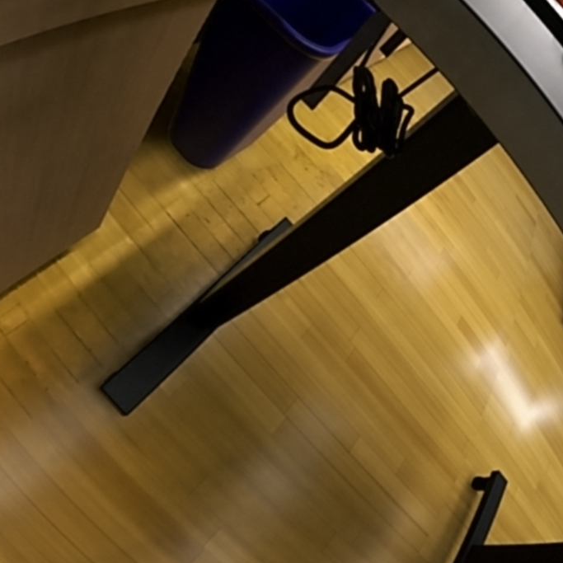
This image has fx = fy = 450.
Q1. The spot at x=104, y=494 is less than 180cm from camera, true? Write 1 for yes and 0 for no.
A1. 1

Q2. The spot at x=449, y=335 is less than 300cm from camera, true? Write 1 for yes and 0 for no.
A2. 1

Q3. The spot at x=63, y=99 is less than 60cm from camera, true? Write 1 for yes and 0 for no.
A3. 1

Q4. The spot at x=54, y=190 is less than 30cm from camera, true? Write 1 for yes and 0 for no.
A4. 0

